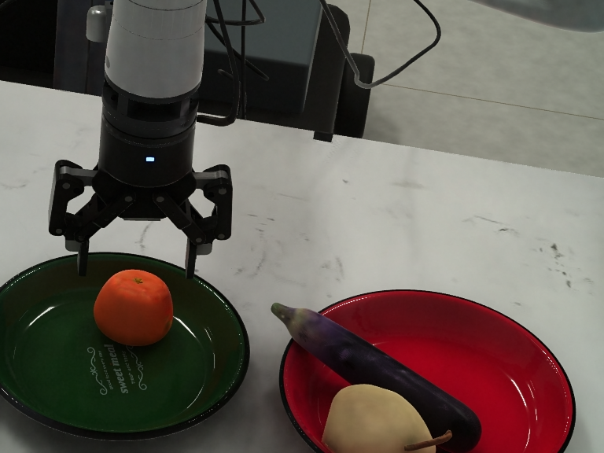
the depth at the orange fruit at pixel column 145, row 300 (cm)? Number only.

191

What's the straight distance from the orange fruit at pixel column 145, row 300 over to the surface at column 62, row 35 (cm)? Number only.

82

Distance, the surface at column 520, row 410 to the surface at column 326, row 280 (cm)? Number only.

22

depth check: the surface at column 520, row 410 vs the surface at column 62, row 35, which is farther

surface at column 62, row 35

